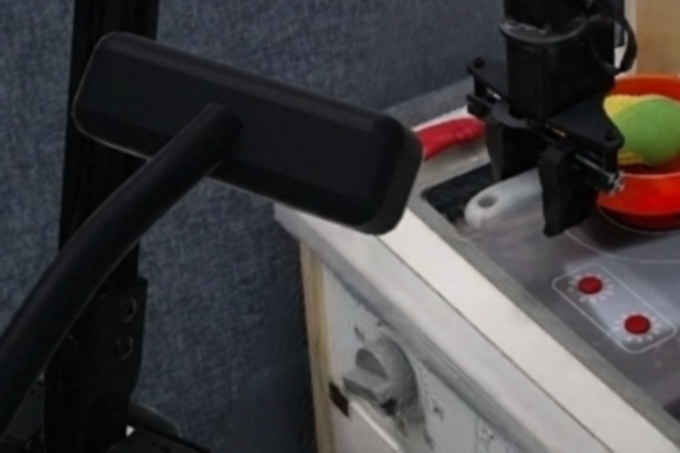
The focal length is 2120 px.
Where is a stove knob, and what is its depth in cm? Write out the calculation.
Position in the image: (393, 396)
Opposite edges: (369, 402), (404, 358)
Size in pixels = √((404 − 369)² + (402 − 358)²) = 56 px
True size ≈ 2.8 cm
Distance = focal length × true size ÷ size in pixels = 2120 × 2.8 ÷ 56 = 106.0 cm
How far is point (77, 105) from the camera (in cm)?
53.2
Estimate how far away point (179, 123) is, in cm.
51.9
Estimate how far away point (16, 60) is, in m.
1.158
